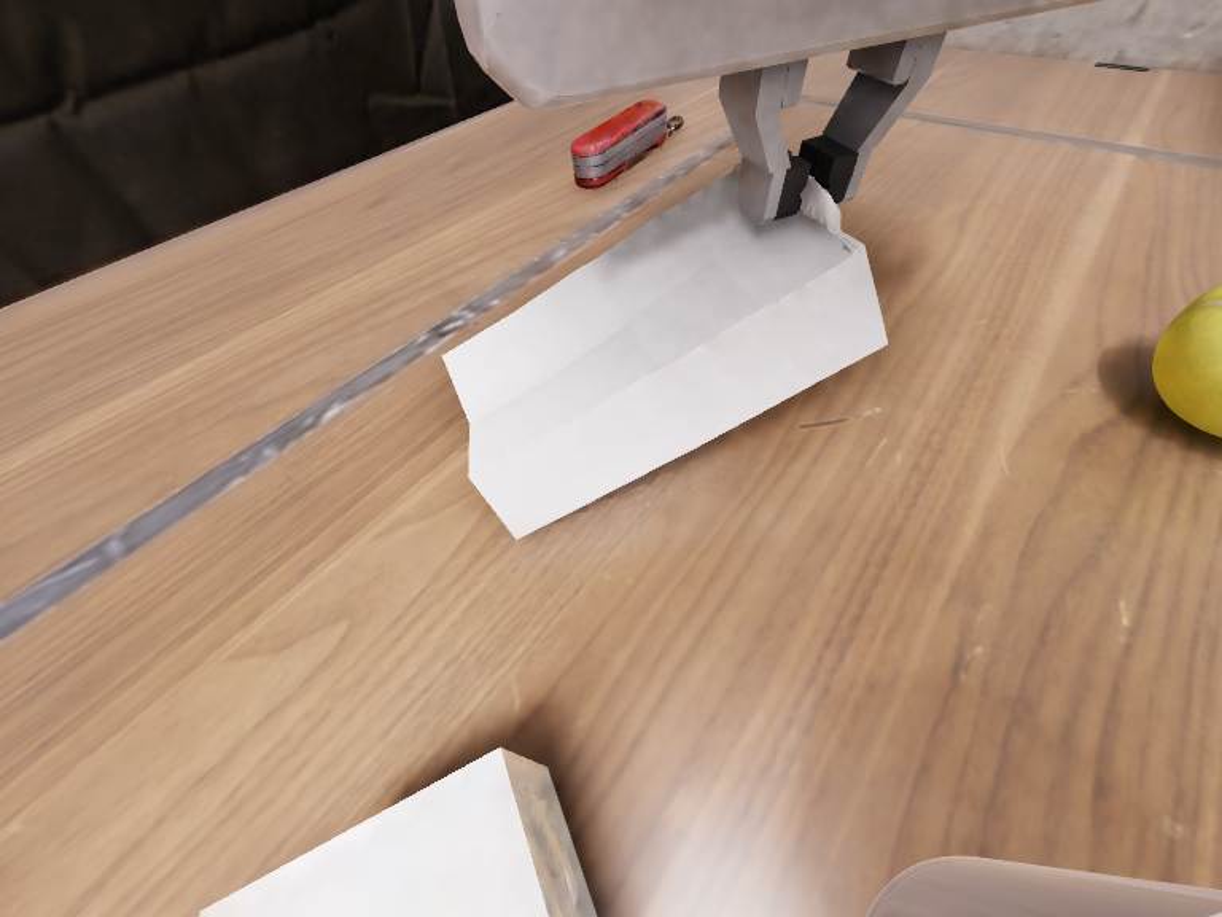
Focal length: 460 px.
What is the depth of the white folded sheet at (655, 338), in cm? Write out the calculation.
Actual size ≈ 15.0 cm
Opposite edges: (469, 439), (848, 235)
Size in pixels = √((848 − 469)² + (439 − 235)²) = 430 px
Depth = focal length × actual size ÷ size in pixels = 460 × 15.0 ÷ 430 = 16.0 cm
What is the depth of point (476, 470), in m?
0.159
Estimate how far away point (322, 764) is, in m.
0.133
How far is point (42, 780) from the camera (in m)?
0.135
